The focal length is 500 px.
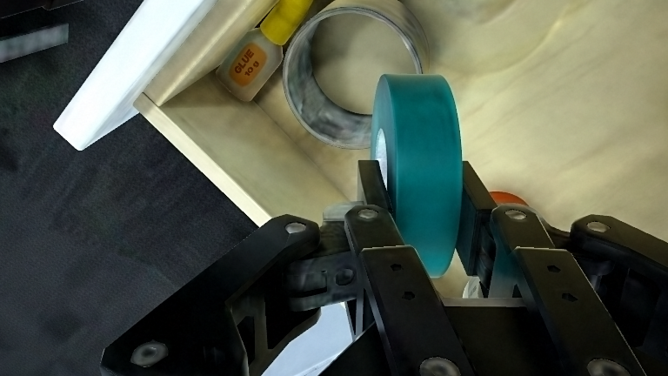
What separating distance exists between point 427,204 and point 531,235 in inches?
1.41

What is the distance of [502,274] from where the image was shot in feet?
0.38

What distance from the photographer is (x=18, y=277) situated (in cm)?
170.1

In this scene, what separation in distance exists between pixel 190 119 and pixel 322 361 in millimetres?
331

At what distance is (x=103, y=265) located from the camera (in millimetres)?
1574

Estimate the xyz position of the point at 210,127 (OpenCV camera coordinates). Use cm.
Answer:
(-7.4, -3.6, 30.1)

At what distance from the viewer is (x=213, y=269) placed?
10.5 centimetres

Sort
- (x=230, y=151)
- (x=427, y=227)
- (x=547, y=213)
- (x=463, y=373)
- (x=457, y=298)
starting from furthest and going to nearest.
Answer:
(x=547, y=213)
(x=230, y=151)
(x=427, y=227)
(x=457, y=298)
(x=463, y=373)

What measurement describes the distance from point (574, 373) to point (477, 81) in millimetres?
259

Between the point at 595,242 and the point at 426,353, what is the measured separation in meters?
0.06

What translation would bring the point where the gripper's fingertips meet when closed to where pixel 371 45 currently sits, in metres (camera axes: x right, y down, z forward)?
(-0.004, -0.089, 0.142)

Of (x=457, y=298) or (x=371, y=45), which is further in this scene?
(x=371, y=45)

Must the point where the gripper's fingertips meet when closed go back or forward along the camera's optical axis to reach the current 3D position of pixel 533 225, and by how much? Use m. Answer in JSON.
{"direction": "back", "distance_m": 0.051}

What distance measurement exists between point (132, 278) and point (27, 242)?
0.36 m

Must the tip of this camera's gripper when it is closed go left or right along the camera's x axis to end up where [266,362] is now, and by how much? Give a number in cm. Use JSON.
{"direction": "left", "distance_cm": 4.3}

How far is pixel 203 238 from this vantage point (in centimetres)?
142.1

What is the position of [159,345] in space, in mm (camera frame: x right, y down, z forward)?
(-29, 27, 85)

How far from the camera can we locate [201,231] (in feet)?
4.62

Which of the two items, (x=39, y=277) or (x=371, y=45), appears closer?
(x=371, y=45)

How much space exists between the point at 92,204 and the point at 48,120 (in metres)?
0.26

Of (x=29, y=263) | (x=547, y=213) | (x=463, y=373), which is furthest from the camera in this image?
(x=29, y=263)

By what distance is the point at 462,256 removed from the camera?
0.15 meters

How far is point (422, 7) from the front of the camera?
29.7 cm

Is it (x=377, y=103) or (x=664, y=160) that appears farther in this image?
(x=664, y=160)

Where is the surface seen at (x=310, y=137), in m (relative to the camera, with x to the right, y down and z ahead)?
(-0.016, -0.035, 0.357)

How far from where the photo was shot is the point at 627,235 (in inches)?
4.69

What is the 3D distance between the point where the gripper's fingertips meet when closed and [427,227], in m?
0.03
